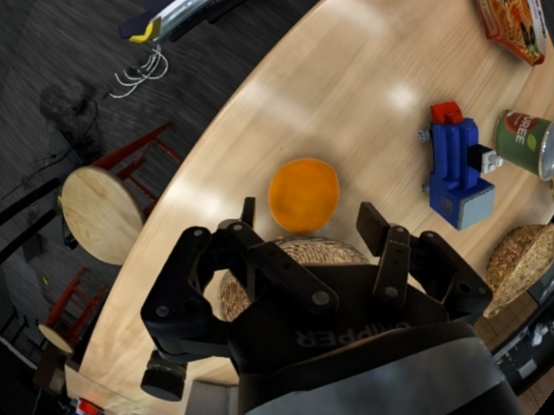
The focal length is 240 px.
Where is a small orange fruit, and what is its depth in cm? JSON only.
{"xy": [306, 180], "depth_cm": 16.2}
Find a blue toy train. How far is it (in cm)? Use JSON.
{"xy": [475, 196], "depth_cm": 15.1}
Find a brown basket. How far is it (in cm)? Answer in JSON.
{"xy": [522, 237], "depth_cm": 20.7}
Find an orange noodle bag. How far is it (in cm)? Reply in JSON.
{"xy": [489, 36], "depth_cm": 13.8}
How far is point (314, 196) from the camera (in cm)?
15.9
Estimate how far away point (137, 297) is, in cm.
27.5
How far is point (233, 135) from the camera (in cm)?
19.3
